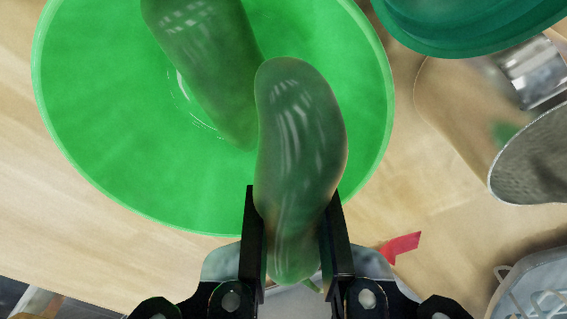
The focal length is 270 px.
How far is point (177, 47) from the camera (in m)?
0.097
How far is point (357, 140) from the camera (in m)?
0.146
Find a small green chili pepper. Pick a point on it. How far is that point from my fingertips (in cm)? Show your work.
Where the fingertips would meet: at (290, 200), depth ≈ 11.5 cm
Small green chili pepper: at (282, 181), depth ≈ 7.7 cm
Ahead = object depth − fingertip depth = 7.7 − 11.5 = -3.8 cm
Right of the fingertips ≈ -0.4 cm
Down from the fingertips ≈ -1.2 cm
Straight-line distance = √(ahead² + right² + down²) = √((-3.8)² + (-0.4)² + (-1.2)²) = 4.0 cm
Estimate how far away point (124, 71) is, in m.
0.145
